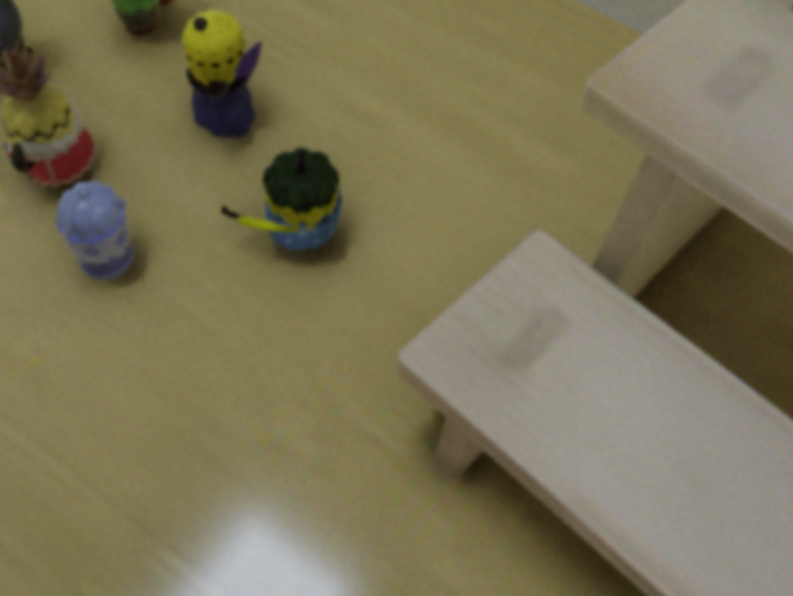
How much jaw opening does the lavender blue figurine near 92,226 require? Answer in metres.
0.023 m
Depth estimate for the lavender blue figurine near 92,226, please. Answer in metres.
0.322 m
